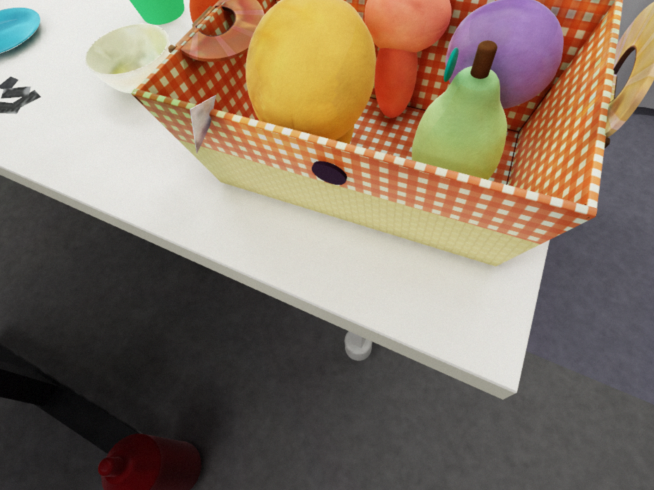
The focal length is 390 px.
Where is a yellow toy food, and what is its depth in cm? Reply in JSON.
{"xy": [295, 81], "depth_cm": 21.7}
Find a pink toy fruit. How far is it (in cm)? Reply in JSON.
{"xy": [416, 3], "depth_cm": 26.0}
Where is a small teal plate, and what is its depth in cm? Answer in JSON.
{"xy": [17, 20], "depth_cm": 49.7}
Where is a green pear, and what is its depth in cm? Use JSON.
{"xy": [464, 125], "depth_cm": 23.5}
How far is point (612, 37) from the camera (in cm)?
23.4
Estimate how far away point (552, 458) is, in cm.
85.7
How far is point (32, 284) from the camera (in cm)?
120.7
